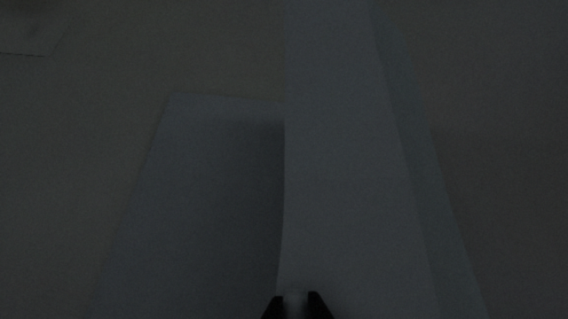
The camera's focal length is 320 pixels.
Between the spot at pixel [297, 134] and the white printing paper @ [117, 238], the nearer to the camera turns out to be the spot at pixel [297, 134].
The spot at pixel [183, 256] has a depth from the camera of 0.266 metres.
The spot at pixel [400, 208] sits 0.123 metres from the camera.
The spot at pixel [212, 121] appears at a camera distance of 0.327 metres.
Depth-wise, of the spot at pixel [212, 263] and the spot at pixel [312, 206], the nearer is the spot at pixel [312, 206].
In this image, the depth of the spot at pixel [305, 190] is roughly 0.132 metres.
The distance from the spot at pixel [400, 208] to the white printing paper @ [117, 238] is 0.248 metres.
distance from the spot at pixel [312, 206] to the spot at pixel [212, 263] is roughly 0.167 metres
